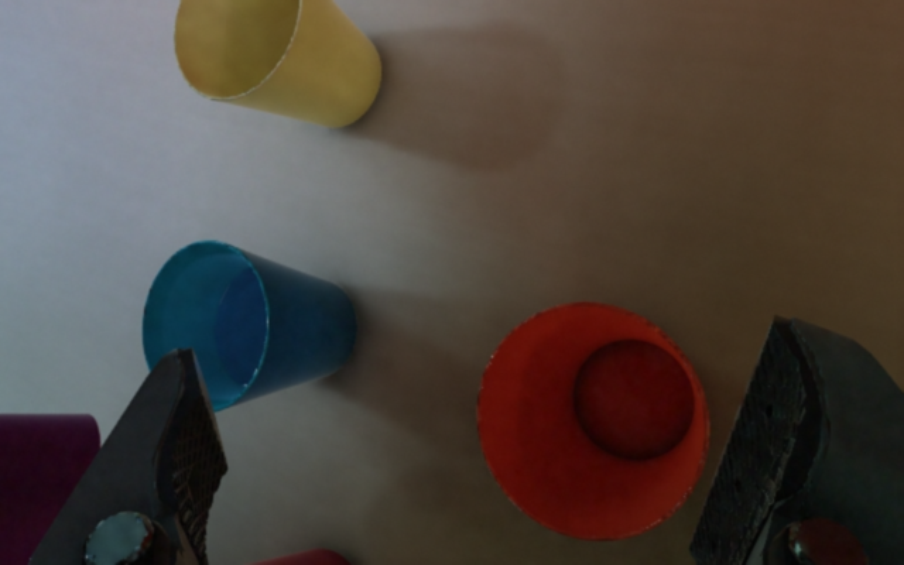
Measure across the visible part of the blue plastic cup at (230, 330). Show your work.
Physical size ≈ 9.6 cm
Edges: (147, 300), (337, 370)
Apparent size = √((337 - 147)² + (370 - 300)²) = 202 px
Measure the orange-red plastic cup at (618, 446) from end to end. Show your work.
Physical size ≈ 7.6 cm
Edges: (507, 335), (679, 507)
Apparent size = √((679 - 507)² + (507 - 335)²) = 243 px
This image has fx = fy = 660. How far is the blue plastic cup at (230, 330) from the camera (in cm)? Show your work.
Distance = focal length × physical size / apparent size = 660 × 9.6 / 202 = 31.4 cm
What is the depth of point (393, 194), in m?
0.345
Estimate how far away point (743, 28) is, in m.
0.276
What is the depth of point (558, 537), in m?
0.293
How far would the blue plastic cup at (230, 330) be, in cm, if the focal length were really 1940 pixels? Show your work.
Distance = focal length × physical size / apparent size = 1940 × 9.6 / 202 = 92.2 cm
